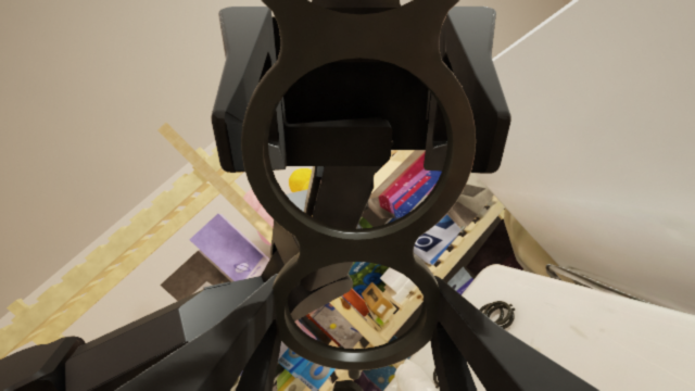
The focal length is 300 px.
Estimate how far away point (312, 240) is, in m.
0.082
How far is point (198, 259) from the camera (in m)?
1.046
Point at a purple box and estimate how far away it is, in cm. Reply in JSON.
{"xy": [219, 231], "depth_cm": 102.4}
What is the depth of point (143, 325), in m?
0.363
